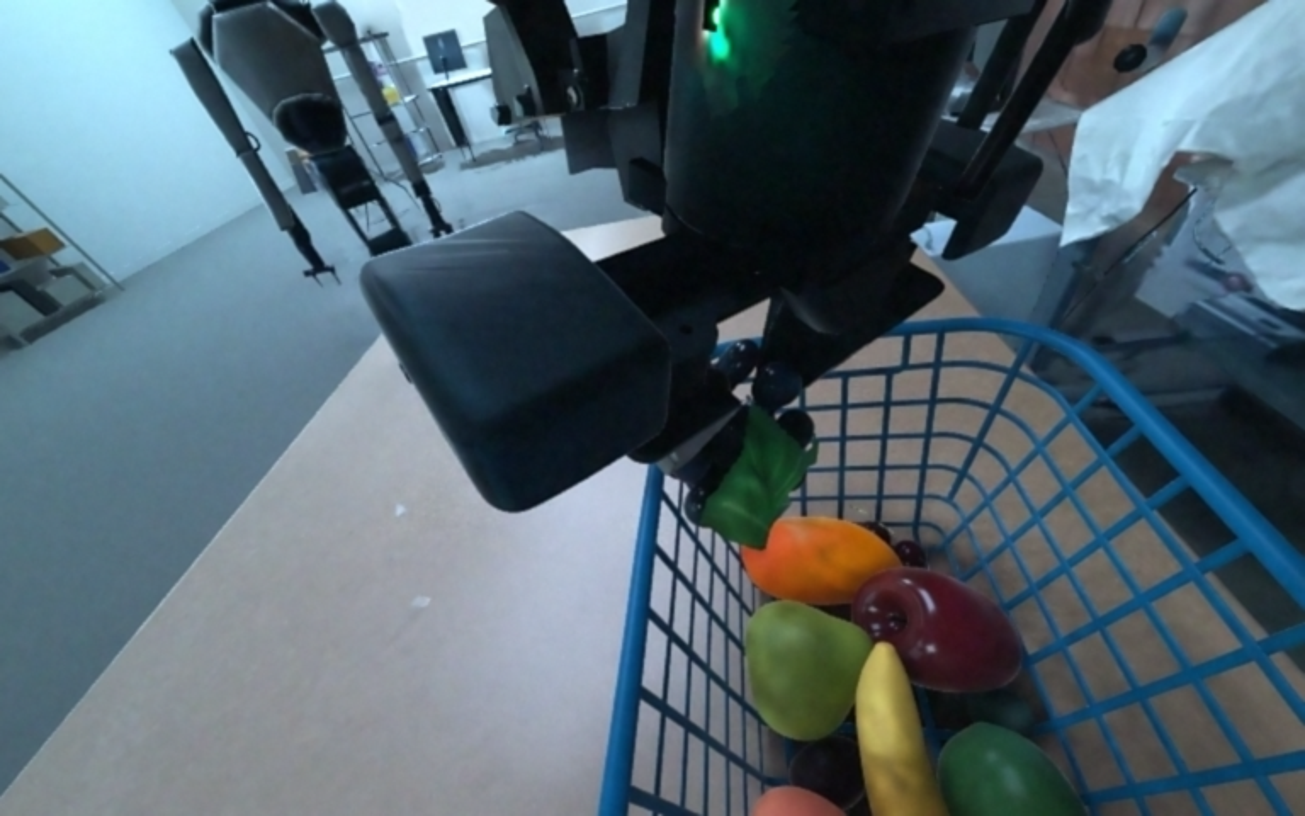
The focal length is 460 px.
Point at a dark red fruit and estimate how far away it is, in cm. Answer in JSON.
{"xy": [976, 650], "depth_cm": 24.8}
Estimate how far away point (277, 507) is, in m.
0.542
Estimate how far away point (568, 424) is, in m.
0.072
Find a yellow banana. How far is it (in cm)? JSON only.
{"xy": [889, 713], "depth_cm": 23.5}
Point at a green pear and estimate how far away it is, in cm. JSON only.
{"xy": [799, 672], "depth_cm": 25.5}
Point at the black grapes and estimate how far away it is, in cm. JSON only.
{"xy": [748, 485], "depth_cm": 16.3}
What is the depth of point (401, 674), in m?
0.370
